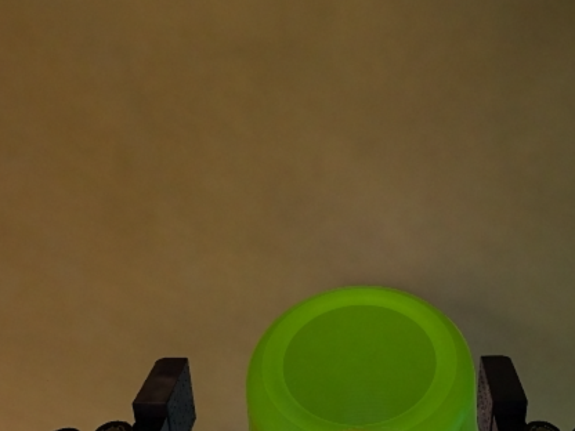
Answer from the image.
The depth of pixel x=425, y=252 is 159 mm.
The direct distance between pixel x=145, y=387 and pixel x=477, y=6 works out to 105 mm.
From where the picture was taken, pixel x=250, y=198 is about 153 mm away.
